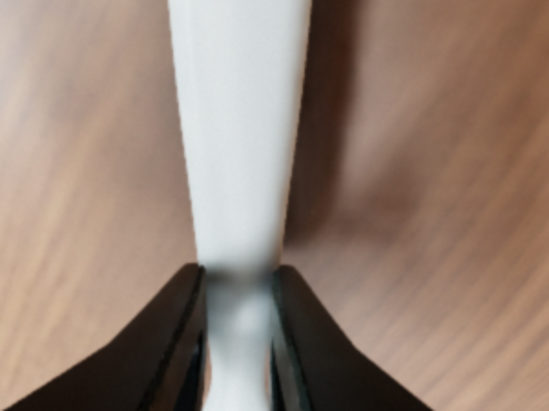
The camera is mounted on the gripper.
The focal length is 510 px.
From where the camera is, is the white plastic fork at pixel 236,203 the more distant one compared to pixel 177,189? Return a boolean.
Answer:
false
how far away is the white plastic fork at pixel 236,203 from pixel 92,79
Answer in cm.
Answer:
4.0 centimeters
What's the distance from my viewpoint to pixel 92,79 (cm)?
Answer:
9.4 centimeters
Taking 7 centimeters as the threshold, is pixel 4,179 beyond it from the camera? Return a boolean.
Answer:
true
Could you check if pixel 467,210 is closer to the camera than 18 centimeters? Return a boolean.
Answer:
true
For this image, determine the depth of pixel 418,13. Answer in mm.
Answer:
84 millimeters
